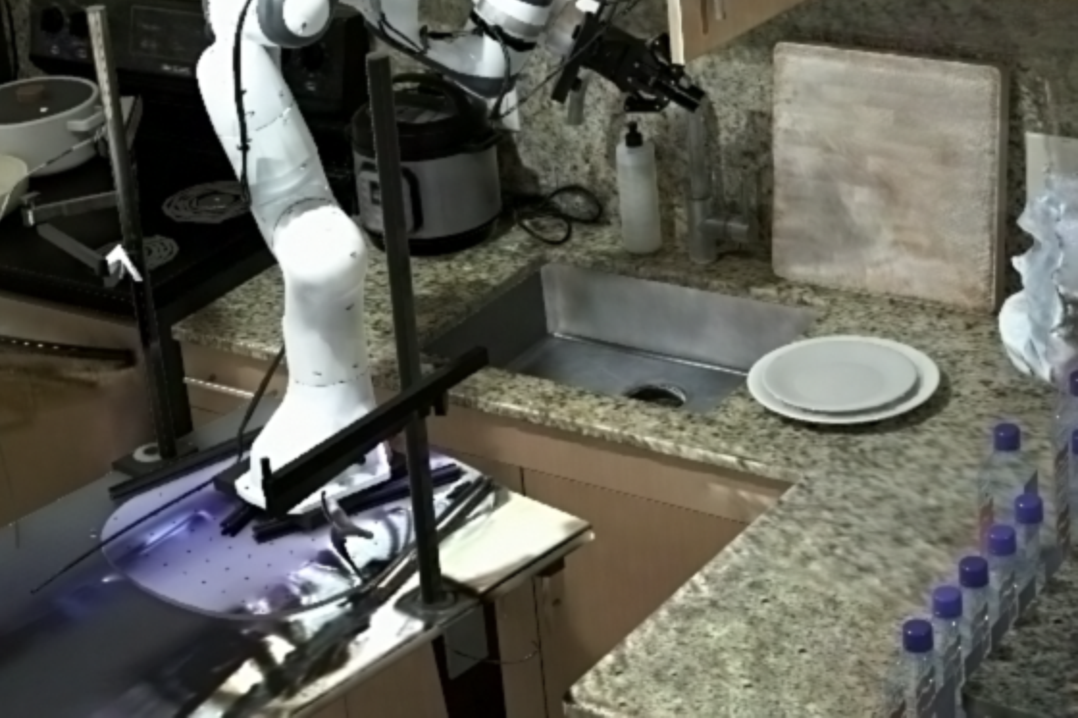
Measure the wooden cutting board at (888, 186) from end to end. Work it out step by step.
True size ≈ 38.1 cm
Opposite edges: (885, 296), (892, 50)
Apparent size = √((892 − 885)² + (296 − 50)²) = 246 px
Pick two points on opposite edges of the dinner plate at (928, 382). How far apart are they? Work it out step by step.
True size ≈ 26.5 cm
Opposite edges: (746, 379), (938, 379)
Apparent size = 938 − 746 = 192 px
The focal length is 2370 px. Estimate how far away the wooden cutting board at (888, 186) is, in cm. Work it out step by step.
Distance from the camera = focal length × true size / apparent size = 2370 × 38.1 / 246 = 367.1 cm
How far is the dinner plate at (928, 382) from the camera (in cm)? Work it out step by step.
Distance from the camera = focal length × true size / apparent size = 2370 × 26.5 / 192 = 327.1 cm
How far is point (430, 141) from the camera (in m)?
3.85
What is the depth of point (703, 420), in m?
3.30
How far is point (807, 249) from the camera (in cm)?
366.6
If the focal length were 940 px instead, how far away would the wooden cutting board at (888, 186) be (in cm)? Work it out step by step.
Distance from the camera = focal length × true size / apparent size = 940 × 38.1 / 246 = 145.6 cm
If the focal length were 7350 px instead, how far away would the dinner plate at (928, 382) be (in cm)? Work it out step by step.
Distance from the camera = focal length × true size / apparent size = 7350 × 26.5 / 192 = 1014.5 cm
